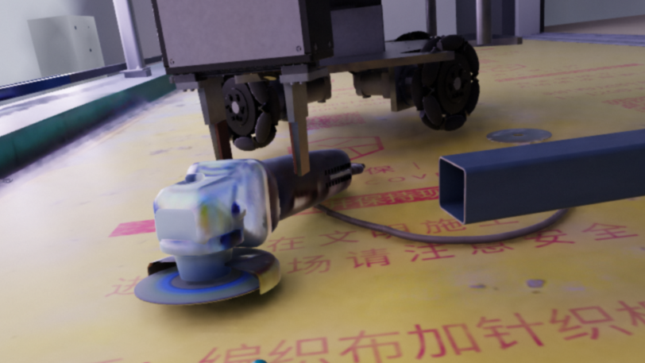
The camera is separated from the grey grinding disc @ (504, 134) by 77.5 cm.
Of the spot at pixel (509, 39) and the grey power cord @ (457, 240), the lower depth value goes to the grey power cord @ (457, 240).
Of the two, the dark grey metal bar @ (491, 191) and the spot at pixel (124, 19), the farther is the spot at pixel (124, 19).
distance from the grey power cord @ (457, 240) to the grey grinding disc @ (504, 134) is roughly 39.2 cm
